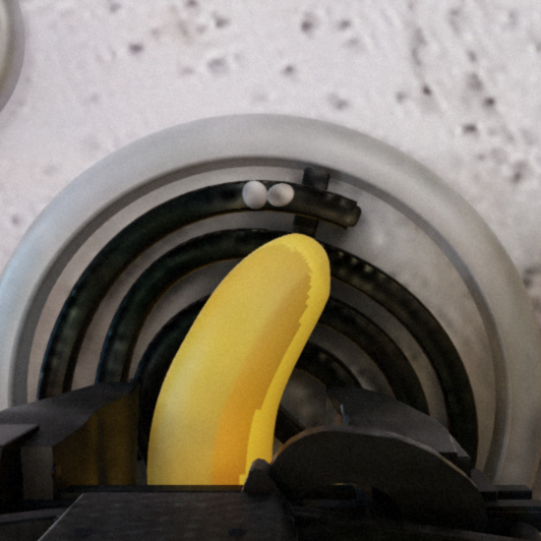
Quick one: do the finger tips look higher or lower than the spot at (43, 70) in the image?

The finger tips are lower in the image.

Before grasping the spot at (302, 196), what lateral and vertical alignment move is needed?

Slide 15mm to the right and 52mm up.

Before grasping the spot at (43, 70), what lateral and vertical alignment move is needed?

Slide 48mm to the left and 84mm up.

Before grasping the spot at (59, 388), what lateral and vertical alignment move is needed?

Slide 39mm to the left and 10mm up.

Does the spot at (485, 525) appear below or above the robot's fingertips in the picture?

The spot at (485, 525) appears below the robot's fingertips in the picture.

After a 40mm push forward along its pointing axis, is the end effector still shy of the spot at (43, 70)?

No

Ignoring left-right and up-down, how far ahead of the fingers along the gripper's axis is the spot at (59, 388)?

7mm forward.

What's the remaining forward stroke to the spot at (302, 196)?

The spot at (302, 196) is 5mm ahead.

